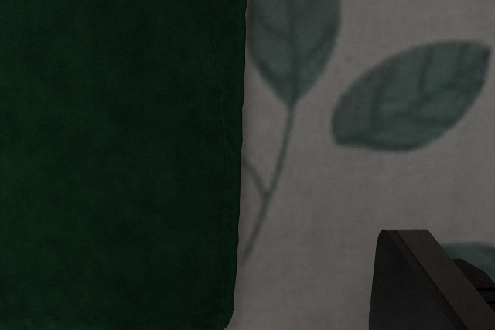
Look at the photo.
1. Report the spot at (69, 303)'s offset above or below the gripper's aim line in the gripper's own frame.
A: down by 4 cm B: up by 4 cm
A
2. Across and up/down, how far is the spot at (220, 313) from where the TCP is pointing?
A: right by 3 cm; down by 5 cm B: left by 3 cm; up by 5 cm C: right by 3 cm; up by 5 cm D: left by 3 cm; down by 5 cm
A
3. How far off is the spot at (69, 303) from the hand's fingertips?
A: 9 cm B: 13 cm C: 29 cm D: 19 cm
A
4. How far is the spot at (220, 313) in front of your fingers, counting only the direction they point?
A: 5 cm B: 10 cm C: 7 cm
C
